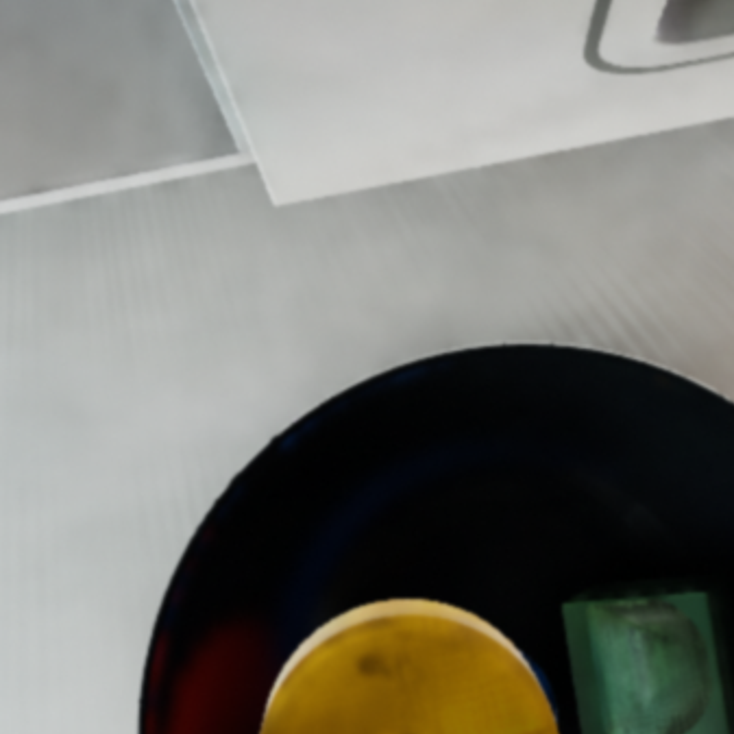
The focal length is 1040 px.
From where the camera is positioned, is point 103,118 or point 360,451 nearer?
point 103,118

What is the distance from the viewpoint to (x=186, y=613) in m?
0.240

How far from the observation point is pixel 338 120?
187 millimetres

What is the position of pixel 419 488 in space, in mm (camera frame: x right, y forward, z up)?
(14, 285, -34)

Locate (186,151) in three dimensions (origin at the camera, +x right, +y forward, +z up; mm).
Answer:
(-39, 226, 46)

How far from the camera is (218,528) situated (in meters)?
0.238

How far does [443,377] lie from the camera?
24.7cm

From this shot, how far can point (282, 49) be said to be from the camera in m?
0.153

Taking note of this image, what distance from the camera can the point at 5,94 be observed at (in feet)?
0.748

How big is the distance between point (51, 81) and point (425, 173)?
0.271ft

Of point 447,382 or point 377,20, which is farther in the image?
point 447,382

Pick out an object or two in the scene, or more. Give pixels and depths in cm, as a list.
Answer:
- yellow round toy block (399, 671): 11.9 cm
- green toy block (654, 693): 24.9 cm

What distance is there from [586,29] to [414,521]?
0.513 ft

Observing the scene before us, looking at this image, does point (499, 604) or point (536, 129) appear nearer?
point (536, 129)

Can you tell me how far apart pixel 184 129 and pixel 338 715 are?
146mm

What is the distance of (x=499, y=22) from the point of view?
0.519 feet

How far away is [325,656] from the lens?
0.119m

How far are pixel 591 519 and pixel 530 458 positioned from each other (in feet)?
0.085
